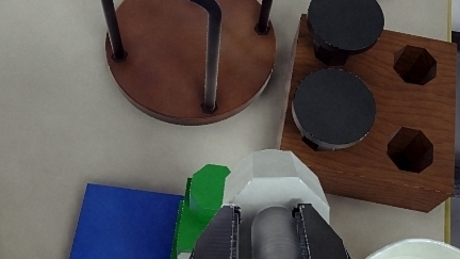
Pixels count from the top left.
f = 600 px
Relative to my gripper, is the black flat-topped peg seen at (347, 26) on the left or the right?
Right

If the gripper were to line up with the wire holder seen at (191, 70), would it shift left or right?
Left

